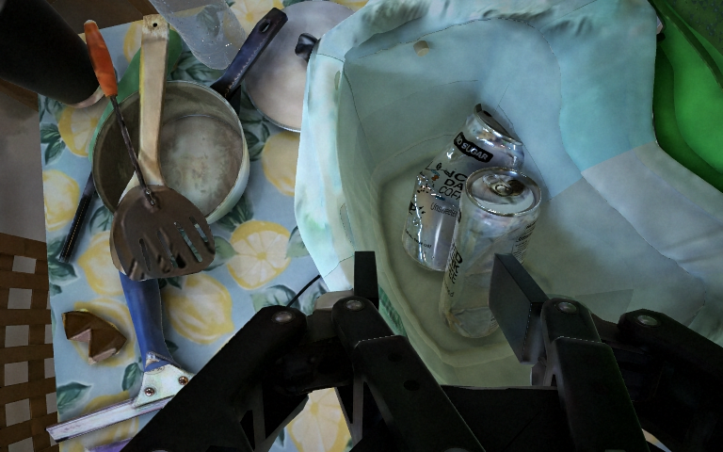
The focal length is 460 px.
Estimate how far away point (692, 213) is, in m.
0.233
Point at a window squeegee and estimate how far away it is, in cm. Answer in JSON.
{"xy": [166, 382], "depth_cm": 45.5}
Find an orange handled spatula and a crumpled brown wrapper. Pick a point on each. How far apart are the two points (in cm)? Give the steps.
Orange handled spatula: pixel (143, 217), depth ≈ 44.1 cm
Crumpled brown wrapper: pixel (97, 336), depth ≈ 47.3 cm
Difference across the image ≈ 13.8 cm
Depth difference = 47.3 - 44.1 = 3.2 cm
Straight-line distance = √(difference across the image² + depth difference²) = √(13.8² + 3.2²) = 14.2 cm
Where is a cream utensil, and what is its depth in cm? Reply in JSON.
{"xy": [156, 68], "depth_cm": 47.0}
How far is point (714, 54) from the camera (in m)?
0.223
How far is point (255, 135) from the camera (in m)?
0.514
